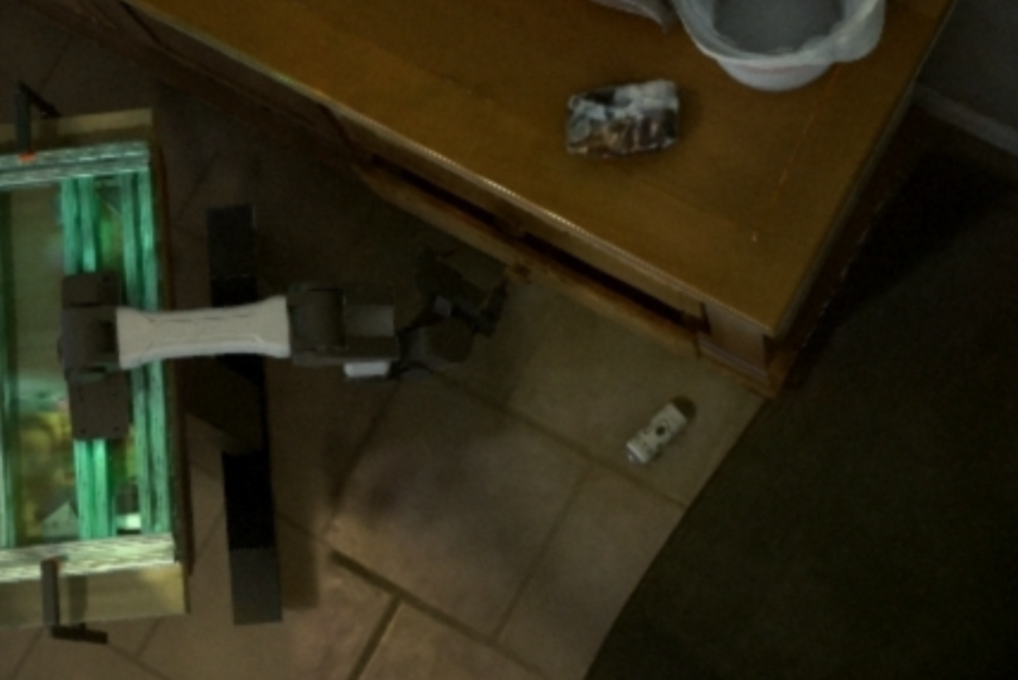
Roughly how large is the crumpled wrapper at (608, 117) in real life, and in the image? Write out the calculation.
Physical size ≈ 12.7 cm
Opposite edges: (567, 115), (677, 121)
Size in pixels = √((677 − 567)² + (121 − 115)²) = 110 px
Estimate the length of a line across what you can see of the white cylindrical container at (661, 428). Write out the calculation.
Physical size ≈ 9.6 cm
Opposite edges: (629, 458), (679, 412)
Size in pixels = √((679 − 629)² + (458 − 412)²) = 68 px
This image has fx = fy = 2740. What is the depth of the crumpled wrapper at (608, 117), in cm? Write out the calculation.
Depth = focal length × physical size ÷ size in pixels = 2740 × 12.7 ÷ 110 = 316.3 cm
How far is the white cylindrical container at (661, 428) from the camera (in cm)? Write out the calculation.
Depth = focal length × physical size ÷ size in pixels = 2740 × 9.6 ÷ 68 = 386.8 cm
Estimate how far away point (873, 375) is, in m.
3.912
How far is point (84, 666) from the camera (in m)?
4.024
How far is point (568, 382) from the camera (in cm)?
398.1
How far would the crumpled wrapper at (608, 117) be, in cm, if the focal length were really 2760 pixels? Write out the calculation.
Depth = focal length × physical size ÷ size in pixels = 2760 × 12.7 ÷ 110 = 318.7 cm
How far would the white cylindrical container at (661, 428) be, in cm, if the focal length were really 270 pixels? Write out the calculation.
Depth = focal length × physical size ÷ size in pixels = 270 × 9.6 ÷ 68 = 38.1 cm
